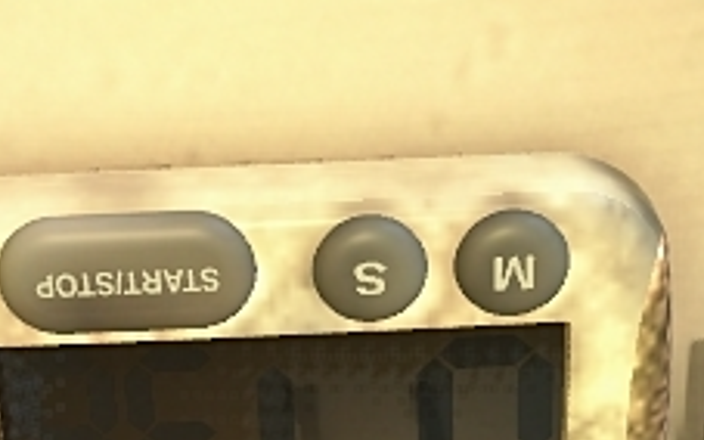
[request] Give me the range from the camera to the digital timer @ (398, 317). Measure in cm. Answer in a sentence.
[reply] I'd say 18.1 cm.
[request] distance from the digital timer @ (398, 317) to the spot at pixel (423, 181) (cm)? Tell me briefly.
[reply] ~1.5 cm
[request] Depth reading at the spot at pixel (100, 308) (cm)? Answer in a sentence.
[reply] I'd estimate 17.7 cm.
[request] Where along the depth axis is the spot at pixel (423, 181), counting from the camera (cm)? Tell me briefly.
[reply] Depth: 17.8 cm.
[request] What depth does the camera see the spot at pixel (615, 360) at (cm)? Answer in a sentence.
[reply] The depth is 18.4 cm.
